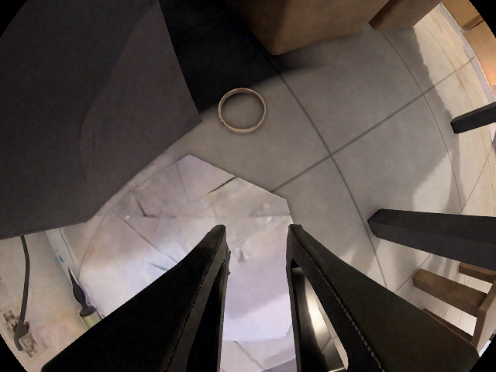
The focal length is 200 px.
To bring the tool in line with the spot at (284, 110), nudge it right.
To bring the tool in line with the spot at (348, 118), nudge it right.
In the photo, the spot at (301, 121) is found to the right of the gripper.
In the pointing direction, the distance still to close between the jaws and the beige tape roll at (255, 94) is 32.3cm.
To be level with the spot at (284, 110), the gripper must still advance 32.4cm.
